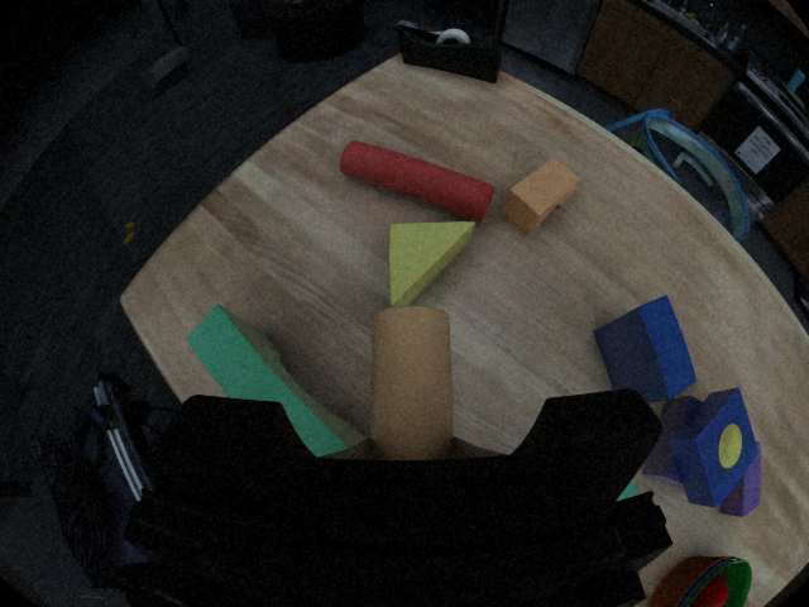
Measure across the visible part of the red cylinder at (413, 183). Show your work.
True size ≈ 3.7 cm
Endpoints: (409, 196), (422, 160)
Apparent size = √((422 − 409)² + (196 − 160)²) = 38 px
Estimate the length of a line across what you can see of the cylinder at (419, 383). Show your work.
True size ≈ 3.6 cm
Endpoints: (371, 383), (451, 383)
Apparent size = 451 − 371 = 80 px
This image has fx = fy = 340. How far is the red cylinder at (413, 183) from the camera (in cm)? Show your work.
Distance = focal length × true size ÷ apparent size = 340 × 3.7 ÷ 38 = 33.1 cm
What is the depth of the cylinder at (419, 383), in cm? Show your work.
Distance = focal length × true size ÷ apparent size = 340 × 3.6 ÷ 80 = 15.3 cm
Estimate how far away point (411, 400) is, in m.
0.136
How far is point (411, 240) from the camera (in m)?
0.269
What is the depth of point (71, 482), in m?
0.267
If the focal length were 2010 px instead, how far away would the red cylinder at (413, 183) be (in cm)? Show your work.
Distance = focal length × true size ÷ apparent size = 2010 × 3.7 ÷ 38 = 195.7 cm
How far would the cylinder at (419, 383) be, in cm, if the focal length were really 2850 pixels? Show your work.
Distance = focal length × true size ÷ apparent size = 2850 × 3.6 ÷ 80 = 128.2 cm
